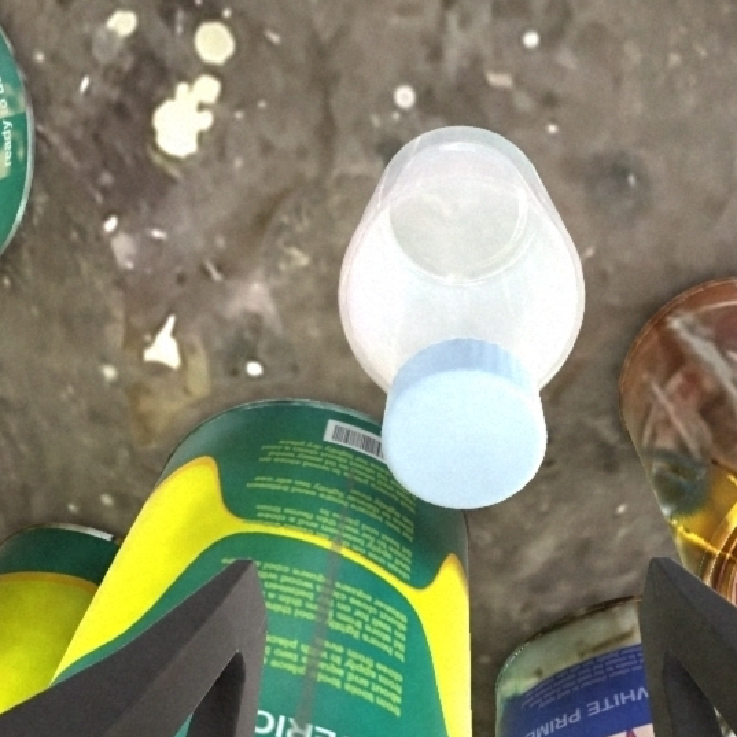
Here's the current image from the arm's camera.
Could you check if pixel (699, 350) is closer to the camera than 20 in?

yes

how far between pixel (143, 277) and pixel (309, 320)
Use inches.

3.1

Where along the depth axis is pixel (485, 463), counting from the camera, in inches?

5.2

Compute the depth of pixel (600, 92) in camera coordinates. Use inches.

10.2

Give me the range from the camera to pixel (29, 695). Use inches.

11.3

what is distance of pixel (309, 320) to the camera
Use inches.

12.5

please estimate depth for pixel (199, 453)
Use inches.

12.4

